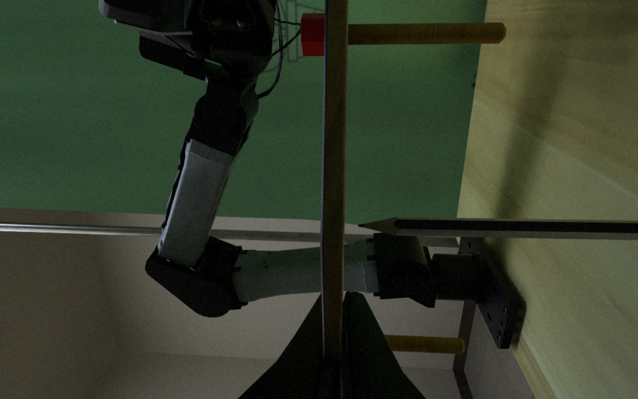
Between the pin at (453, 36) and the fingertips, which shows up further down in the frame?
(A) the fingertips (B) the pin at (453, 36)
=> A
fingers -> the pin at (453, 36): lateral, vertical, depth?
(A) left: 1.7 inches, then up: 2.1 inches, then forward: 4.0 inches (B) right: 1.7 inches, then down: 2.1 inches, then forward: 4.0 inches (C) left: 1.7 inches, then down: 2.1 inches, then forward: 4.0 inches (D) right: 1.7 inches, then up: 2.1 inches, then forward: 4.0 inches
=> D
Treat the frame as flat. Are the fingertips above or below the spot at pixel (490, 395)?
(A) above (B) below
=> A
